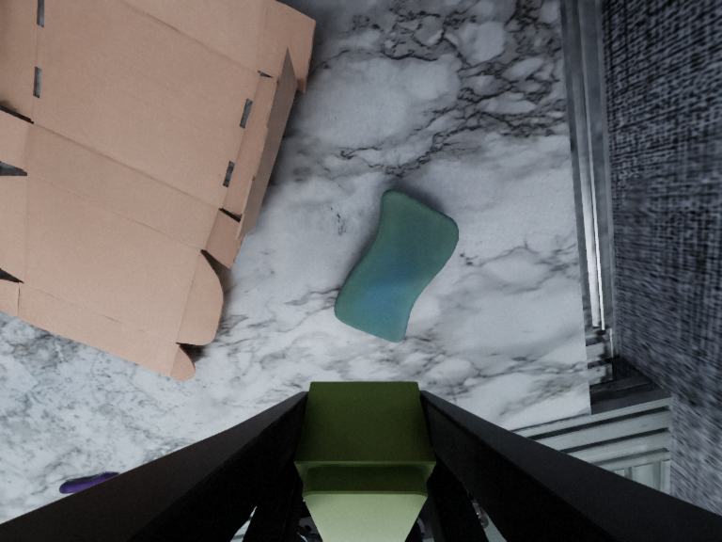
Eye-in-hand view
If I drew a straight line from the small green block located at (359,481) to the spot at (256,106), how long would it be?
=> Around 20.8 cm
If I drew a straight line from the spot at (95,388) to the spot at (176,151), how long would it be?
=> Around 26.8 cm
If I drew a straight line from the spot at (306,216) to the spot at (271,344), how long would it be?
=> Around 12.9 cm
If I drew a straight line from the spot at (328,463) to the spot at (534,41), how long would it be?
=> Around 25.1 cm
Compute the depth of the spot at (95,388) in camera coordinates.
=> Around 22.9 cm
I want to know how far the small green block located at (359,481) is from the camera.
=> Around 4.6 cm
